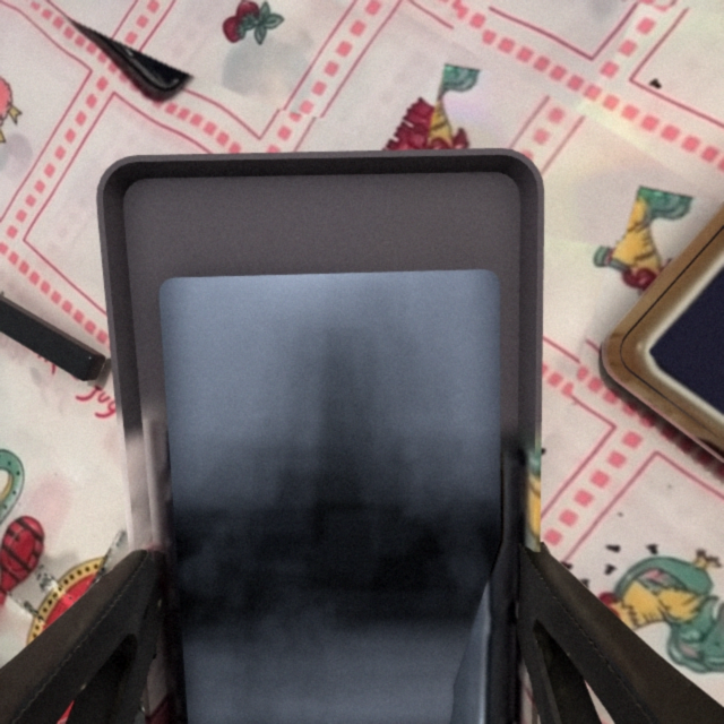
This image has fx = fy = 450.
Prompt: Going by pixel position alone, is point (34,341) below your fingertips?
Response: no

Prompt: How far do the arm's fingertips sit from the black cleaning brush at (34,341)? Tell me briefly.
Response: roughly 5.7 inches

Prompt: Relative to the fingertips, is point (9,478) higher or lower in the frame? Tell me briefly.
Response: Point (9,478) is higher in the frame.

